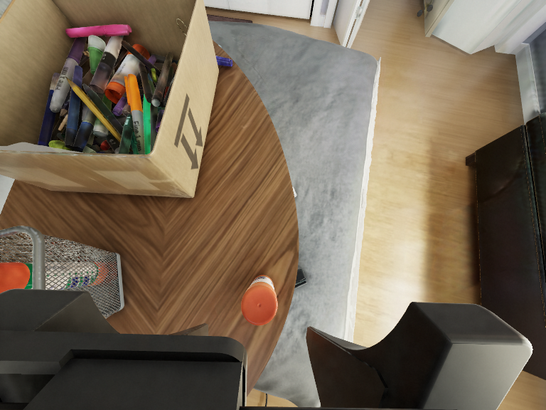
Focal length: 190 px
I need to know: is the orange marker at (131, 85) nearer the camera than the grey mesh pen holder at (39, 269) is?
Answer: No
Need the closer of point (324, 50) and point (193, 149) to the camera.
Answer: Point (193, 149)
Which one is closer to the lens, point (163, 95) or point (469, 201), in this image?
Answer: Point (163, 95)
